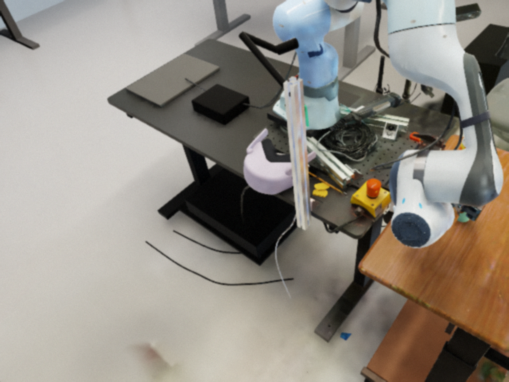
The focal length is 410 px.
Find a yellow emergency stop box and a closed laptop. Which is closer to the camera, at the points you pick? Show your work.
Yellow emergency stop box: at (367, 197), depth ≈ 106.9 cm
Closed laptop: at (172, 84), depth ≈ 165.1 cm
Compare the depths: 106.9 < 165.1
Closer: yellow emergency stop box
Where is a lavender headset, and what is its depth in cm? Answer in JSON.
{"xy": [268, 169], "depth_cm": 116.0}
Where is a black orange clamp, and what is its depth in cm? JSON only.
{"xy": [419, 136], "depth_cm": 125.7}
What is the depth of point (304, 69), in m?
1.156
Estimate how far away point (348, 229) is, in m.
1.075
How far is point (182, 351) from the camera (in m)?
1.668
